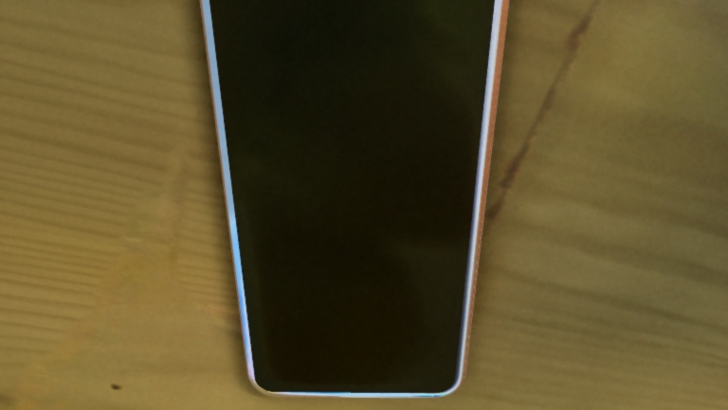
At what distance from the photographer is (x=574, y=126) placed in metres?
0.178

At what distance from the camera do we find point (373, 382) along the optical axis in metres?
0.216

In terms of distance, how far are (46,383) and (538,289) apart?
0.633ft

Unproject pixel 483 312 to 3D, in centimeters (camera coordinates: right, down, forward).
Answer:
(4.3, 3.9, 21.3)

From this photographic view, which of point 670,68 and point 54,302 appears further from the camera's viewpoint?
point 54,302

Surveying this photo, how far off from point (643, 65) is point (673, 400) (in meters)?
0.141

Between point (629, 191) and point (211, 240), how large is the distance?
13.8 centimetres

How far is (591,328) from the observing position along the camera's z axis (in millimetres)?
216

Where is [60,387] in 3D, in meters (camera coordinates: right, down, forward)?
(-0.121, 0.072, 0.233)

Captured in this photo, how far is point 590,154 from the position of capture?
7.17 inches

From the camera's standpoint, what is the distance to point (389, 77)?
0.161 m

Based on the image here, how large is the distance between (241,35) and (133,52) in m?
0.036

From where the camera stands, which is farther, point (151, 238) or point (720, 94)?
point (151, 238)

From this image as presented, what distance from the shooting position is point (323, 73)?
0.161m

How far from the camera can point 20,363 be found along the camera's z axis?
0.744 feet

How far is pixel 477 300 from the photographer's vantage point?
0.210 metres

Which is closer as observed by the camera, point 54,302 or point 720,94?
point 720,94
